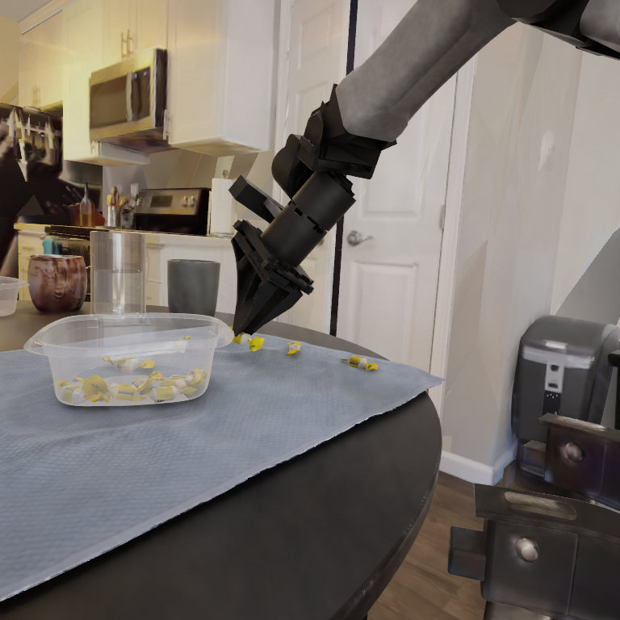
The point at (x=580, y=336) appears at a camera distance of 71 inches.
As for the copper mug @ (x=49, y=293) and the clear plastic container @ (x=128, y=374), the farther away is the copper mug.
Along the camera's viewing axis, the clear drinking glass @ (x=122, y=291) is 31 inches out.
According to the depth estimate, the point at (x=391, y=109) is 17 inches from the camera.
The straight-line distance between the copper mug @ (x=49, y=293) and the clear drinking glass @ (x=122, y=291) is 6 inches.
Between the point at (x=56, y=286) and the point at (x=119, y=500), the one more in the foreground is the point at (x=119, y=500).
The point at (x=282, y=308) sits 22 inches from the camera.
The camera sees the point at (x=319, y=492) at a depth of 11 inches.
